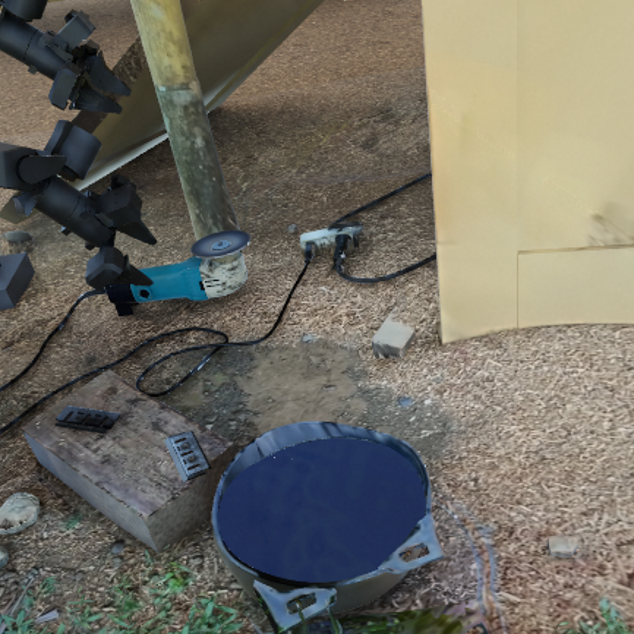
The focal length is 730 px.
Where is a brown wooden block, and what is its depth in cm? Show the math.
Pixel: (125, 475)
Opposite edges: (91, 505), (162, 402)
Size in pixels = sqrt((162 - 91)^2 + (505 - 402)^2) = 125 px
Actual size ≈ 15.8 cm
Distance from the camera = focal length * actual size / size in pixels = 730 * 15.8 / 125 = 92.3 cm
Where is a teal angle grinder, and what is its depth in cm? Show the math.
Pixel: (221, 249)
Opposite edges: (118, 314), (243, 252)
Size in pixels = sqrt((243 - 118)^2 + (314 - 252)^2) = 140 px
Actual size ≈ 24.7 cm
Distance from the camera = focal length * actual size / size in pixels = 730 * 24.7 / 140 = 128.8 cm
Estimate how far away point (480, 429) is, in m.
0.920
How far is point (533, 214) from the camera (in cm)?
93.7
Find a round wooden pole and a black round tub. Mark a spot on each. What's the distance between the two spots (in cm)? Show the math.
Round wooden pole: at (177, 106), depth ≈ 120.1 cm
Black round tub: at (292, 478), depth ≈ 81.8 cm
Difference across the image ≈ 61.4 cm
Depth difference = 120.1 - 81.8 = 38.3 cm
Distance = sqrt(difference across the image^2 + depth difference^2) = sqrt(61.4^2 + 38.3^2) = 72.4 cm
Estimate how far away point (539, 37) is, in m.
0.831
